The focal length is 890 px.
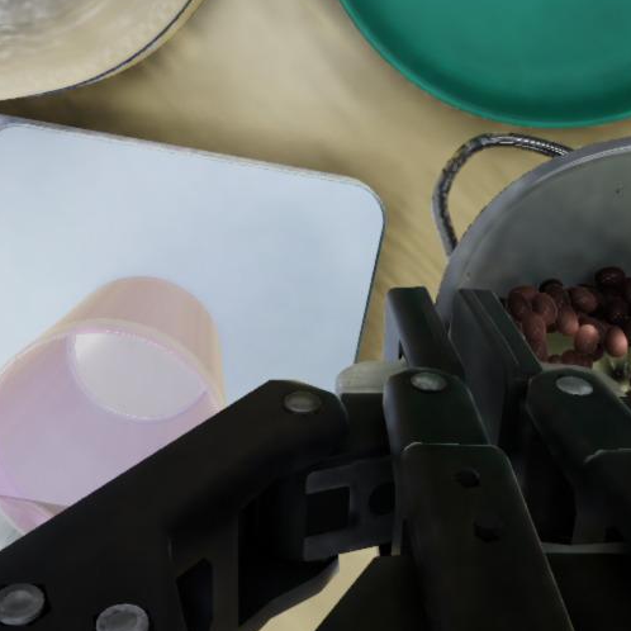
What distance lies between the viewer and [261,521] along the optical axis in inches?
4.91

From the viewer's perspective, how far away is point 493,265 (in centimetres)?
20.3

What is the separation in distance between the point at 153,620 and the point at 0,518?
328 millimetres

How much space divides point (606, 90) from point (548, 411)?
0.800 feet

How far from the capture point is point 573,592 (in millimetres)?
94

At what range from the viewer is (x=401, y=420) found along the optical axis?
4.62 inches

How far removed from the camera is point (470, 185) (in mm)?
350

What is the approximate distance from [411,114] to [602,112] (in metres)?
0.069

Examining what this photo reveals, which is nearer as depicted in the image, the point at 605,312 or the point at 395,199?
the point at 605,312

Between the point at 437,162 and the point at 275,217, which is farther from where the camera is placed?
the point at 437,162

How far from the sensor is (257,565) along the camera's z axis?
4.92 inches

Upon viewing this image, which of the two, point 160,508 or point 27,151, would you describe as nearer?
point 160,508

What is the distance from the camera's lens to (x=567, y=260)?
224 mm

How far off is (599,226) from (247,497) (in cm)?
13.7

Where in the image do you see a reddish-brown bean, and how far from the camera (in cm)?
(613, 293), 22.3 cm

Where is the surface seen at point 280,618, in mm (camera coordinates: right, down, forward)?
(-16, 135, 407)

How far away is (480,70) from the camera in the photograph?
33.3 centimetres

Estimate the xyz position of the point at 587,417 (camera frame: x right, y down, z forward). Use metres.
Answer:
(0.036, 0.013, 0.121)
